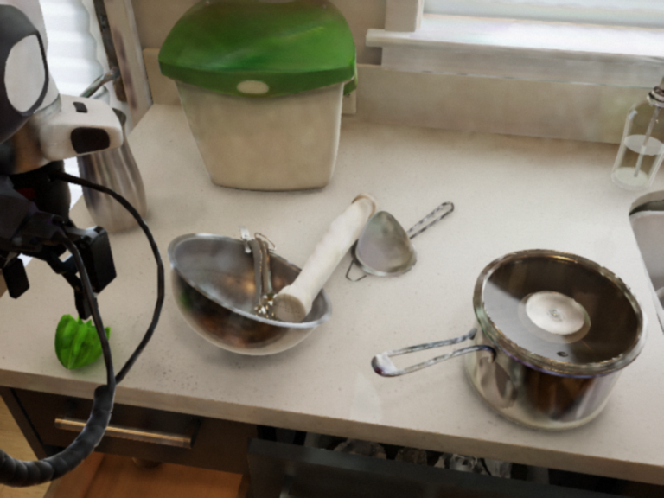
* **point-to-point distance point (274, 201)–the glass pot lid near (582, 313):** 488 mm.
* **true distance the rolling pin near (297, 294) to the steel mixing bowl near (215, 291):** 141 mm.
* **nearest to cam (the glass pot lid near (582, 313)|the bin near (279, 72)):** The glass pot lid.
